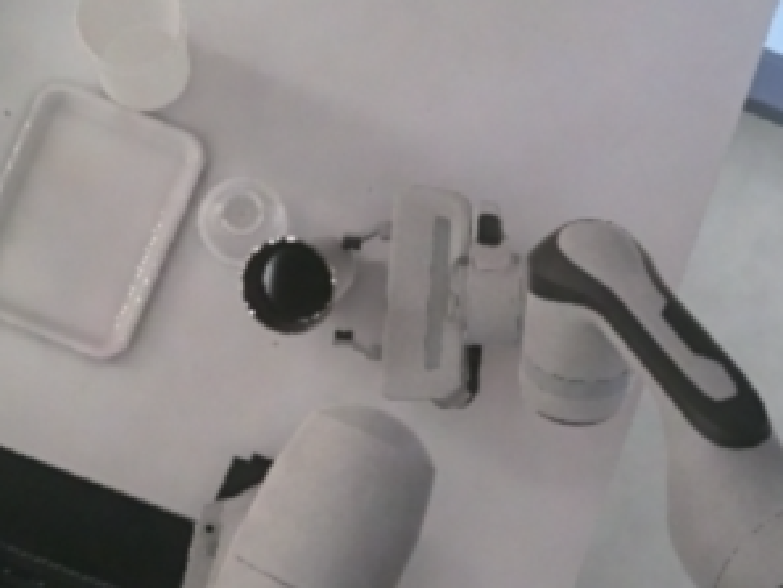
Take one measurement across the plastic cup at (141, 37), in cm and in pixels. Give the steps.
Real size ≈ 9.7 cm
Edge pixels: (76, 41), (186, 35)
Apparent size = sqrt((186 - 76)^2 + (41 - 35)^2) = 110 px
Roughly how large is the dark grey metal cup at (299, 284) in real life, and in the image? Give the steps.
Real size ≈ 10.4 cm
Edge pixels: (240, 284), (350, 284)
Apparent size = 350 - 240 = 110 px
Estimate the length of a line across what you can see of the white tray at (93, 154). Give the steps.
Real size ≈ 23.7 cm
Edge pixels: (33, 332), (128, 108)
Apparent size = sqrt((128 - 33)^2 + (332 - 108)^2) = 243 px
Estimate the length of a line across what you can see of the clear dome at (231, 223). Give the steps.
Real size ≈ 8.5 cm
Edge pixels: (203, 244), (274, 192)
Apparent size = sqrt((274 - 203)^2 + (244 - 192)^2) = 88 px
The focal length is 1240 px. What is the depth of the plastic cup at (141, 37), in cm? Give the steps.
Distance from the camera = focal length * real size / apparent size = 1240 * 9.7 / 110 = 109.3 cm
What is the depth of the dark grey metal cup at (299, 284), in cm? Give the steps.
Distance from the camera = focal length * real size / apparent size = 1240 * 10.4 / 110 = 117.2 cm
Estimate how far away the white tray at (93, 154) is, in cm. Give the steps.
Distance from the camera = focal length * real size / apparent size = 1240 * 23.7 / 243 = 120.9 cm
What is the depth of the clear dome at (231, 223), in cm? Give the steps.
Distance from the camera = focal length * real size / apparent size = 1240 * 8.5 / 88 = 119.8 cm
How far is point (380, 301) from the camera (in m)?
1.226
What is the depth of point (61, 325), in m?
1.200
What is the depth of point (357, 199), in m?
1.235
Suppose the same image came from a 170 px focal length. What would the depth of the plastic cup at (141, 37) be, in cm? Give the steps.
Distance from the camera = focal length * real size / apparent size = 170 * 9.7 / 110 = 15.0 cm
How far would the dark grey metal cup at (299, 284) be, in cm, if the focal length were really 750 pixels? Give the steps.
Distance from the camera = focal length * real size / apparent size = 750 * 10.4 / 110 = 70.9 cm
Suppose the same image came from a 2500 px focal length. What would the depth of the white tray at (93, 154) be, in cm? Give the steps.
Distance from the camera = focal length * real size / apparent size = 2500 * 23.7 / 243 = 243.8 cm
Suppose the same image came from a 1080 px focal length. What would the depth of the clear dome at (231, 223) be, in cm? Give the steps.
Distance from the camera = focal length * real size / apparent size = 1080 * 8.5 / 88 = 104.3 cm
